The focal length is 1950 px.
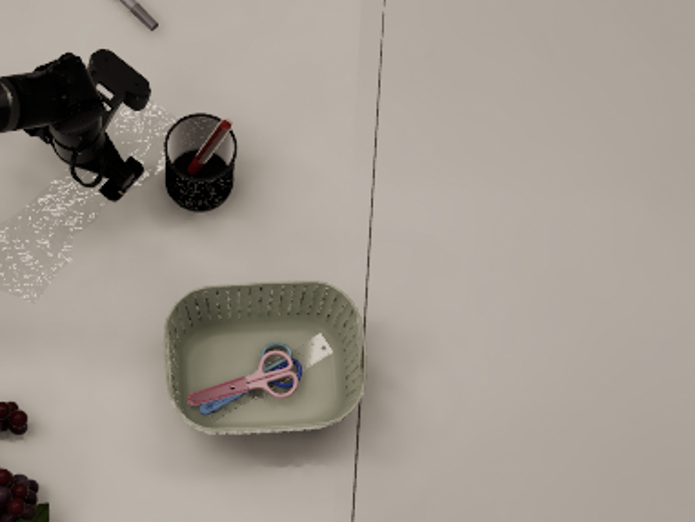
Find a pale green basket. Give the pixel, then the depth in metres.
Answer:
[204,362], 2.240 metres

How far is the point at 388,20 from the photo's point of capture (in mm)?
2397

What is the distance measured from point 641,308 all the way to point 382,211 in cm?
32.4

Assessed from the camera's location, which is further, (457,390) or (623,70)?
(623,70)

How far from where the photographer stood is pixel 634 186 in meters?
2.357

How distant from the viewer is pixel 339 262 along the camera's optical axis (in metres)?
2.295

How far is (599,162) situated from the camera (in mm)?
2363

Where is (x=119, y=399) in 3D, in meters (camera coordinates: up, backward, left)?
(-0.158, -2.221, 0.261)

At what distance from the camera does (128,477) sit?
2194mm

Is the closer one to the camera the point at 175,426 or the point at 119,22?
the point at 175,426

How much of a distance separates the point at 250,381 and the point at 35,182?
35.3 cm

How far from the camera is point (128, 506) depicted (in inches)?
85.96

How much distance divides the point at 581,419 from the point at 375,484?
0.826 feet

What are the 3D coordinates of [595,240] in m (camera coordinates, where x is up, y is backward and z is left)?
(0.024, -2.331, -0.294)

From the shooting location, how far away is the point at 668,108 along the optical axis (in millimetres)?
2393

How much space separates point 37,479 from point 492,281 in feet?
1.897

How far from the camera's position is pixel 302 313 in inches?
88.58
